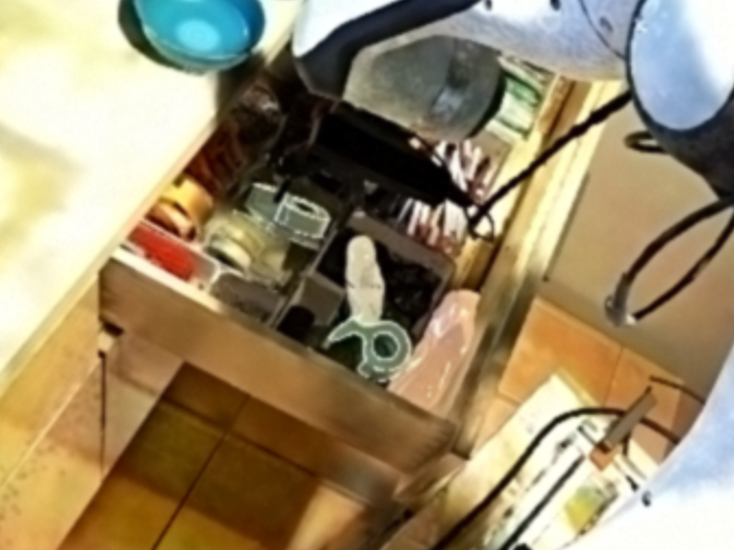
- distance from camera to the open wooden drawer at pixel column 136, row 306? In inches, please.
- Approximately 35 inches.
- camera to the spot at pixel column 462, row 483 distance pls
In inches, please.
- It's 35 inches away.
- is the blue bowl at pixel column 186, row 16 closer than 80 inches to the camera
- yes
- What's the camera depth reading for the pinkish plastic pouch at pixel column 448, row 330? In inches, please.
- I'd say 37 inches.
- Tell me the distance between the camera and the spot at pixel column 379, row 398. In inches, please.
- Close to 32 inches.
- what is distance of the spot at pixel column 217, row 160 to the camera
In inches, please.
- Estimated at 39 inches.
